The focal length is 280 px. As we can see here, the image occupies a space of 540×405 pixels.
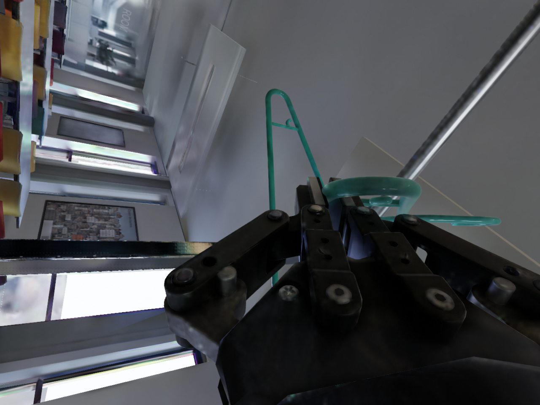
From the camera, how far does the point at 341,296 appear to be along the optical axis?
0.070 meters

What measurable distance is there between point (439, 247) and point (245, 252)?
0.072 m

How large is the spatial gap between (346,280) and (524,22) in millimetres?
436

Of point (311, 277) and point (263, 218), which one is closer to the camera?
point (311, 277)

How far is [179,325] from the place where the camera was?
8.4 centimetres

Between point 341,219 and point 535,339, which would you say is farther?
point 341,219

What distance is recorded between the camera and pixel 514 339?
7.3 cm

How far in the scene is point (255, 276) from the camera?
0.359 ft

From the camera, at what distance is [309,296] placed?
82 millimetres

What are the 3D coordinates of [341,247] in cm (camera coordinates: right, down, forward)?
(2.4, 1.5, 9.3)

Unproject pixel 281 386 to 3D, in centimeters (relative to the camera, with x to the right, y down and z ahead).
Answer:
(0.2, 3.9, 6.0)

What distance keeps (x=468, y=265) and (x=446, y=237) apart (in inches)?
0.54

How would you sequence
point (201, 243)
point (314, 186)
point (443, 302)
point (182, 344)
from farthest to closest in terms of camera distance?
1. point (201, 243)
2. point (314, 186)
3. point (182, 344)
4. point (443, 302)

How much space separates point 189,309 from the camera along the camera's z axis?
0.275 feet

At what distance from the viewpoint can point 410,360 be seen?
0.217 ft

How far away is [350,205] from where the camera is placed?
133 mm

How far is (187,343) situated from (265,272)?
0.038 m
